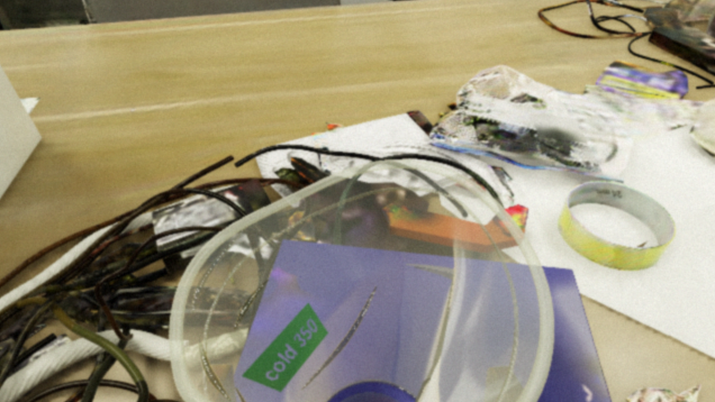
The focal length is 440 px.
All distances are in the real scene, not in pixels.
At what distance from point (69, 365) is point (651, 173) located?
527 millimetres

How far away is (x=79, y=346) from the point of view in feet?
0.948

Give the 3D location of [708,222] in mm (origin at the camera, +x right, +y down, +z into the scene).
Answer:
(312, 19, 392)

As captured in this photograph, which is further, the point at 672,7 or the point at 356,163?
the point at 672,7

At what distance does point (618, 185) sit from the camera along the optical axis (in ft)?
1.289

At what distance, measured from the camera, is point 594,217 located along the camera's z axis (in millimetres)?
398

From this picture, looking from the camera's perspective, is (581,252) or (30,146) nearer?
(581,252)

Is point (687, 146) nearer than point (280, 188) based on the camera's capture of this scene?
No

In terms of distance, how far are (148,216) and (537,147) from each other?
0.366 m

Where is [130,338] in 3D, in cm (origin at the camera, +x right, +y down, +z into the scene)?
(-15.2, 9.2, 29.5)

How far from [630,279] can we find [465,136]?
19.2cm

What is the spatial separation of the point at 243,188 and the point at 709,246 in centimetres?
40.0

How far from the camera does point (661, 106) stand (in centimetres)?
54.2

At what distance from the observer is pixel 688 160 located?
1.514 ft

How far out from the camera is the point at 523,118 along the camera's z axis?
476mm

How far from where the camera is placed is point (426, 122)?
514mm

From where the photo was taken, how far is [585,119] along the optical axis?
47.9cm
